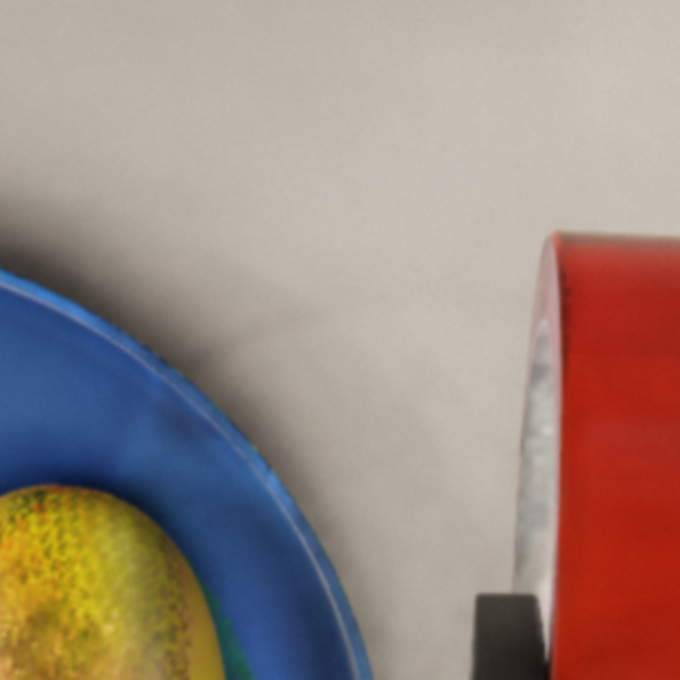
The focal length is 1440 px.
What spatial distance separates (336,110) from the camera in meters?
0.320

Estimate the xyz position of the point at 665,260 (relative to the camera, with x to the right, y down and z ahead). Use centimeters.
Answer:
(3.7, -0.9, 16.5)

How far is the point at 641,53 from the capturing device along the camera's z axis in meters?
0.309

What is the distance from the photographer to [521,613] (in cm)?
15.4

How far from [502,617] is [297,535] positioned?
0.179 metres

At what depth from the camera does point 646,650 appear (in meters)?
0.137

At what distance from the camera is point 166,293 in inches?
13.11

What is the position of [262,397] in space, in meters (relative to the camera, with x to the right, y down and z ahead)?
(-0.018, 0.013, 0.334)

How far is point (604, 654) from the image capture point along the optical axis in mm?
137

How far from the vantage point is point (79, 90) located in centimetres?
32.7

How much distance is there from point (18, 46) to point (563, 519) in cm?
22.3

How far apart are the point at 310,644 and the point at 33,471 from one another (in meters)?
0.076

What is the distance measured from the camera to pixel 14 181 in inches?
13.11

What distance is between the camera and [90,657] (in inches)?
12.36

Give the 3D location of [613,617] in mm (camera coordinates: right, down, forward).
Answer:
(27, 27, 138)

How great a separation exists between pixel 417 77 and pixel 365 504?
0.097 metres
